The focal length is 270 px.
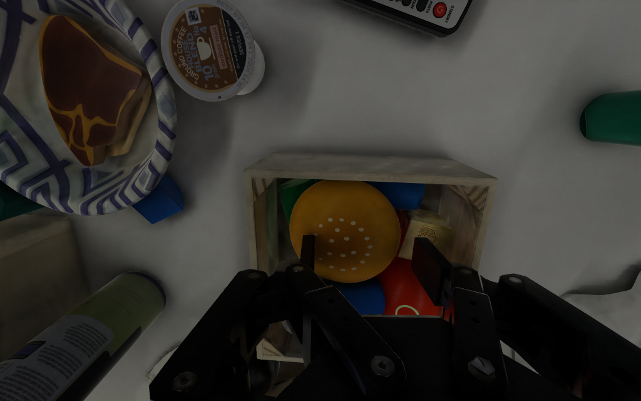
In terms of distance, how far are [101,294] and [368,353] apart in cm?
23.0

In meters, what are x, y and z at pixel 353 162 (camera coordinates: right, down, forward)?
(0.020, -0.023, 0.167)

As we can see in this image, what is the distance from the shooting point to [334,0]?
0.170 meters

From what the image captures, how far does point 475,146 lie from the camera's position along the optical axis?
7.53 inches

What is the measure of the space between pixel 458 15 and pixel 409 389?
179 millimetres

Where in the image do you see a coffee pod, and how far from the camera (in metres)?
(226, 67), 0.144 metres

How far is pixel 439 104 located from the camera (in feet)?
0.606

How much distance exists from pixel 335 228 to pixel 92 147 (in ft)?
0.586

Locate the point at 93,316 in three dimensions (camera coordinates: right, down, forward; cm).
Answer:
(-15.9, 8.1, 18.9)

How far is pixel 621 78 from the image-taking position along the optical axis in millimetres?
173

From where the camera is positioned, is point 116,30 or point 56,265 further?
point 56,265

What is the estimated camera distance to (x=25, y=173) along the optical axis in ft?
0.608

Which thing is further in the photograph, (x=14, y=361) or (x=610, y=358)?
(x=14, y=361)

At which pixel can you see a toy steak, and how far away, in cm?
(79, 92), 17.8 cm

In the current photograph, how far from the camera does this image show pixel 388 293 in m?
0.180

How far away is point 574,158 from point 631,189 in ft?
0.164

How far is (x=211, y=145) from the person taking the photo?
20.4 centimetres

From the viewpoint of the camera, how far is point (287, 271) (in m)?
0.116

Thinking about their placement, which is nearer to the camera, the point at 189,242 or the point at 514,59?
the point at 514,59
